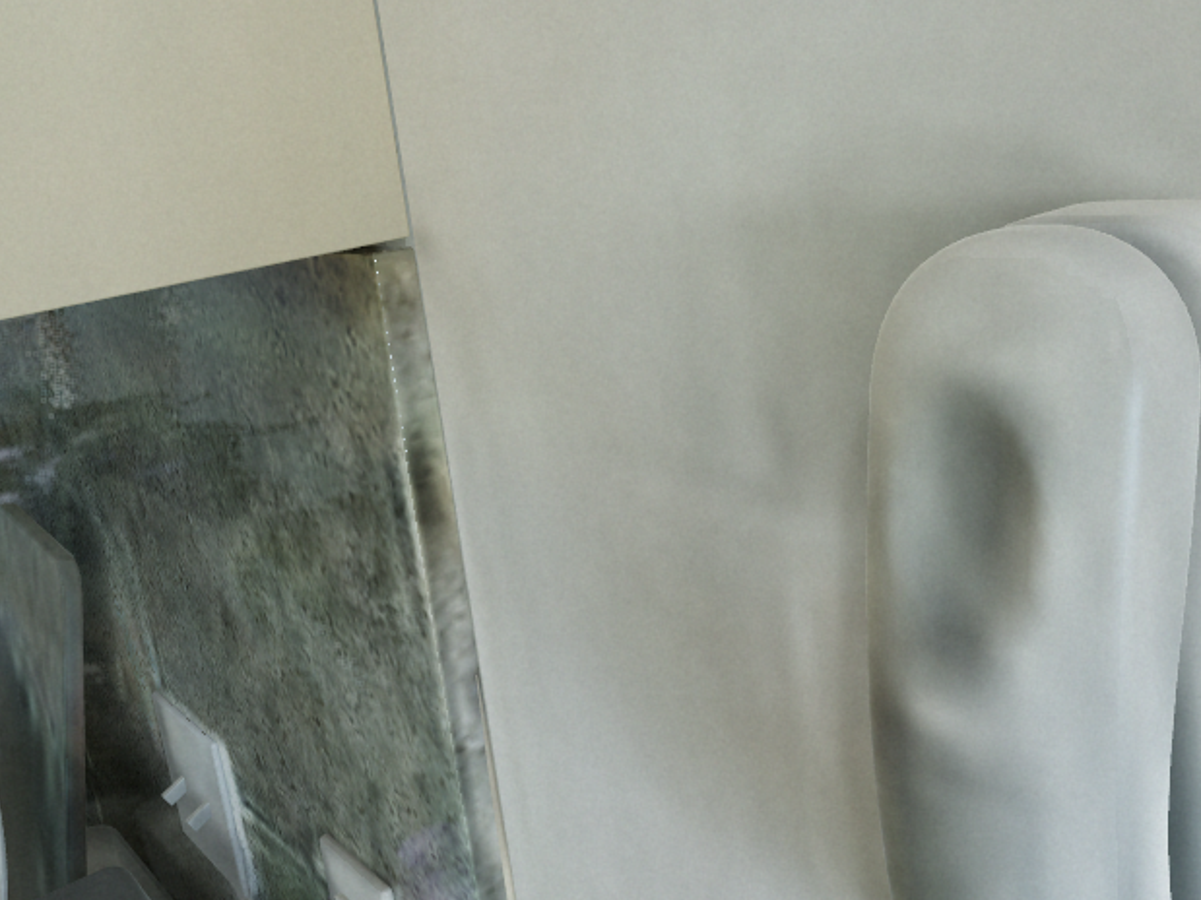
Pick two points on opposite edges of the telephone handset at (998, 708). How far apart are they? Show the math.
True size ≈ 5.6 cm
Edges: (869, 708), (1173, 708)
Size in pixels = 1173 − 869 = 304 px
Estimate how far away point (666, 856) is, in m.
0.45
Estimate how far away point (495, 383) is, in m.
0.46
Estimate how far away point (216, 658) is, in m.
0.76
